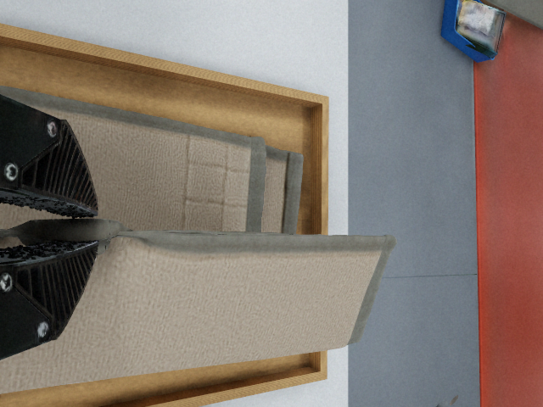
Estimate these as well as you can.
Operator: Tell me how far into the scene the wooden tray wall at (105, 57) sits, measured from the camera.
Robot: 12.7 in
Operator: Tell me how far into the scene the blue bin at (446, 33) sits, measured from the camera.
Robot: 73.6 in
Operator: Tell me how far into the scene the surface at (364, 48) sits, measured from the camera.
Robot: 64.7 in
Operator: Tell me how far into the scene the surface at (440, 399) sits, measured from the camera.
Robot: 70.5 in
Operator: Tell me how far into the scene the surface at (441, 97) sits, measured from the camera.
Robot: 74.2 in
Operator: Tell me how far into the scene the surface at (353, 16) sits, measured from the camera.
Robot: 63.8 in
